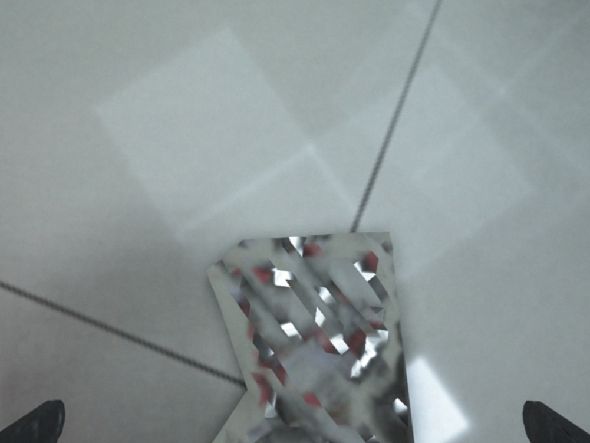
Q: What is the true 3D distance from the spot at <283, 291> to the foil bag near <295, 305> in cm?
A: ~0.7 cm
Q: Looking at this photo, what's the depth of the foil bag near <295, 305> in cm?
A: ~17.5 cm
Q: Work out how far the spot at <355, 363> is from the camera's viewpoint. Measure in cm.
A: ~16.9 cm
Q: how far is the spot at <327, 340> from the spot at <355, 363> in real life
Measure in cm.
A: ~1.2 cm
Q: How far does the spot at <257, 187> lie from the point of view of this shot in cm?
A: ~19.9 cm
